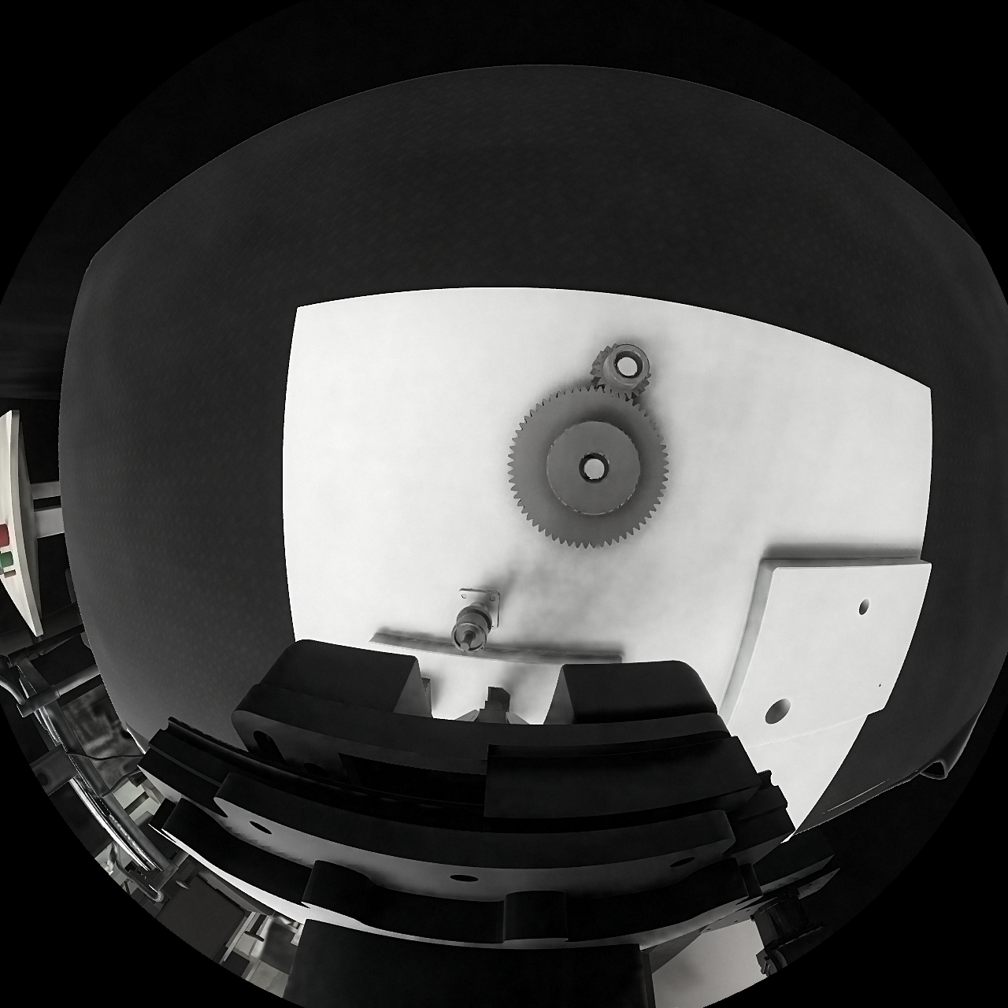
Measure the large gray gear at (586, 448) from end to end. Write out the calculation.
True size ≈ 6.1 cm
Edge pixels: (581, 388), (595, 546)
Size in pixels = sqrt((595 - 581)^2 + (546 - 388)^2) = 159 px
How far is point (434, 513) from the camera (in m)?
0.156
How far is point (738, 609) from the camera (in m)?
0.148
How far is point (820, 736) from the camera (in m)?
0.151
